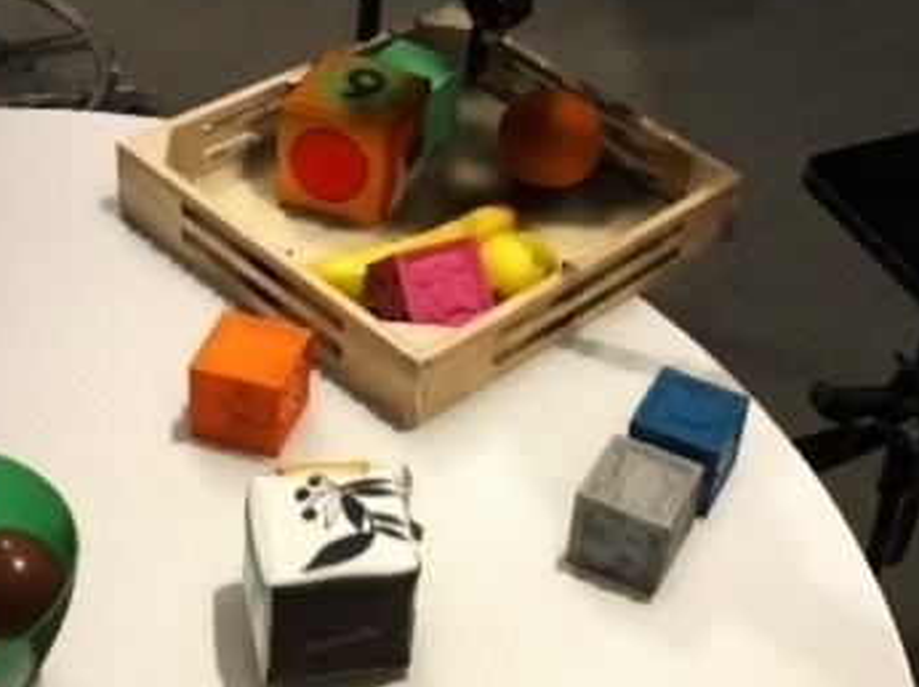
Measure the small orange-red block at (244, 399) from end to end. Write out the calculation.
Real size ≈ 7.4 cm
Edges: (233, 447), (264, 319)
Apparent size = √((264 - 233)² + (447 - 319)²) = 132 px
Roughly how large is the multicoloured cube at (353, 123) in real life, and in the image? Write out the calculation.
Real size ≈ 10.8 cm
Edges: (329, 212), (372, 58)
Apparent size = √((372 - 329)² + (212 - 58)²) = 160 px
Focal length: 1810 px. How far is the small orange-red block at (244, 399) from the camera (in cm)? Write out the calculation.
Depth = focal length · real size / apparent size = 1810 · 7.4 / 132 = 101.5 cm
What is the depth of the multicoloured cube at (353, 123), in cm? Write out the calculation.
Depth = focal length · real size / apparent size = 1810 · 10.8 / 160 = 122.2 cm
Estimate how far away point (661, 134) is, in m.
1.241
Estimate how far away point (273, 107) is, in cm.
124.1
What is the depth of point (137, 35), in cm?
274.3
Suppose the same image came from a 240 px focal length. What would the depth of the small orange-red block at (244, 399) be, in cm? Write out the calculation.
Depth = focal length · real size / apparent size = 240 · 7.4 / 132 = 13.5 cm
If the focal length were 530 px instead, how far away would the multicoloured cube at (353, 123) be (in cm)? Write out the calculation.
Depth = focal length · real size / apparent size = 530 · 10.8 / 160 = 35.8 cm
